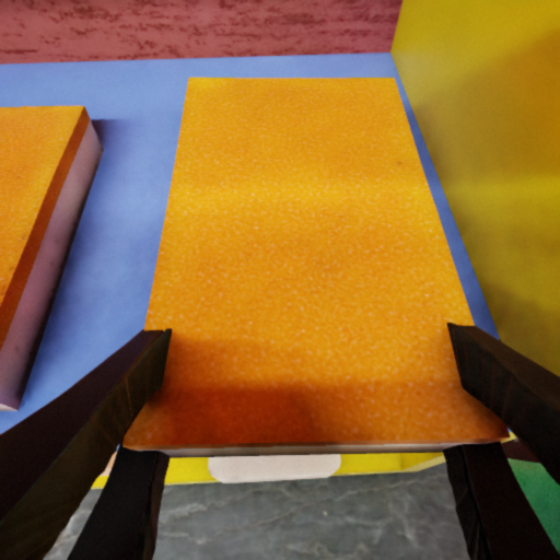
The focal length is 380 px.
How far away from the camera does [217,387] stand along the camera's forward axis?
0.240ft

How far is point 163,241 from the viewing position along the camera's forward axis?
91 mm

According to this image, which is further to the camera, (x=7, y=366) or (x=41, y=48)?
(x=41, y=48)

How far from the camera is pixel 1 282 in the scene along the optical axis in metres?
0.107

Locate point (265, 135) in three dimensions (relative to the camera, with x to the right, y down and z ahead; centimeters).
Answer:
(-0.4, -4.3, 11.2)

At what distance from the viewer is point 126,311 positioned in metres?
0.127

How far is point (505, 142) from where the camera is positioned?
11.4 centimetres

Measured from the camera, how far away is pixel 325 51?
1.233 feet

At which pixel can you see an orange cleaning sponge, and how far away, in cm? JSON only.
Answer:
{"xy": [315, 195], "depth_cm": 10.0}

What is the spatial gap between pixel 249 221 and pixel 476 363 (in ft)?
0.192

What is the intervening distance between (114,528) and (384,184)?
0.097m

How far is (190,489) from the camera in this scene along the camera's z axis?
0.226m

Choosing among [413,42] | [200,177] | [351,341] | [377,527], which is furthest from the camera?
[377,527]

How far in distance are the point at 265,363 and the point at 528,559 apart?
57mm

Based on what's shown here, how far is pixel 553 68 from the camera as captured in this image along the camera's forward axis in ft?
0.310

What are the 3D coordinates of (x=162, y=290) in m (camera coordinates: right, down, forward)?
(-0.026, 0.002, 0.084)

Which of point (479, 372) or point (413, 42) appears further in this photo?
point (413, 42)

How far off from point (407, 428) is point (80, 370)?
97 mm
